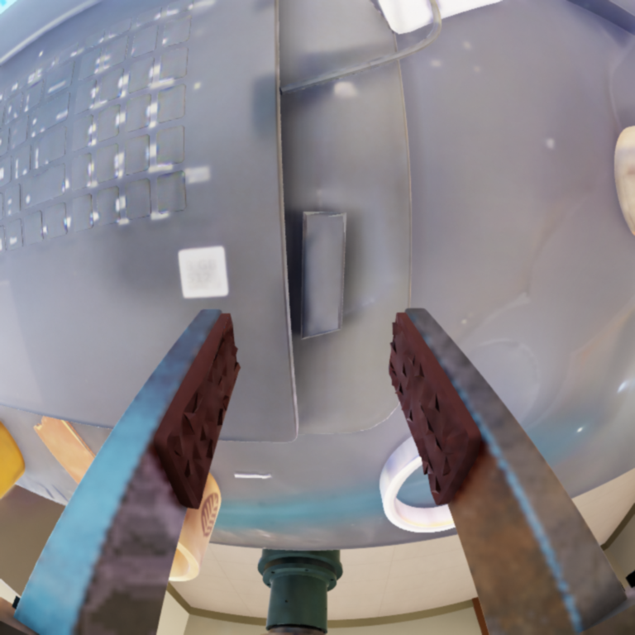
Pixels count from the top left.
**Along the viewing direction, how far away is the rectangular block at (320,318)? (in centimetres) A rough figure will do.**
The rectangular block at (320,318) sits about 13 centimetres away.

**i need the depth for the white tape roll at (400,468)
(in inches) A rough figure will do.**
Around 6 inches.

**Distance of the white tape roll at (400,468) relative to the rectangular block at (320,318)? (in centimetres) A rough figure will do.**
10 centimetres

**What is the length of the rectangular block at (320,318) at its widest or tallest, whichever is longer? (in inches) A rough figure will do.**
2 inches.

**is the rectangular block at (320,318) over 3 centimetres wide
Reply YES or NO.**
NO

